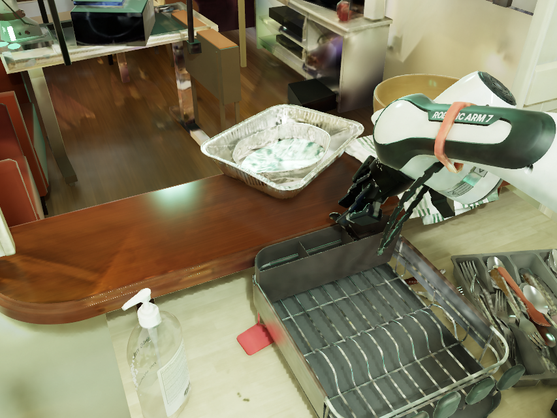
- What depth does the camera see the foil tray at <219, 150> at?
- 1.141 metres.
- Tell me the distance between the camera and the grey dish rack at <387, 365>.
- 0.913 metres.
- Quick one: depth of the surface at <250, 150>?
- 1.208 metres.
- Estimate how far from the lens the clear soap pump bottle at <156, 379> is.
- 0.762 metres.
